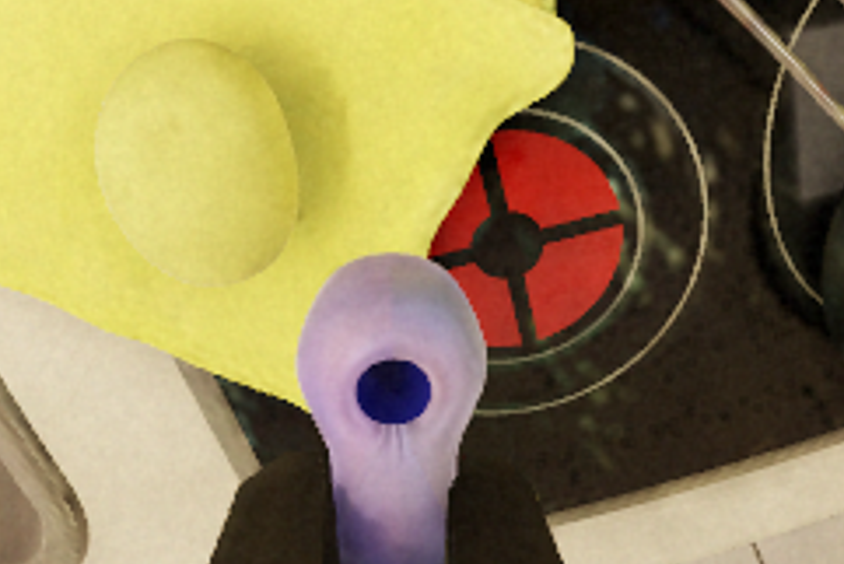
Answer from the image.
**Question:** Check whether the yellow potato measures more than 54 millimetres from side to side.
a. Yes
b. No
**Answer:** b.

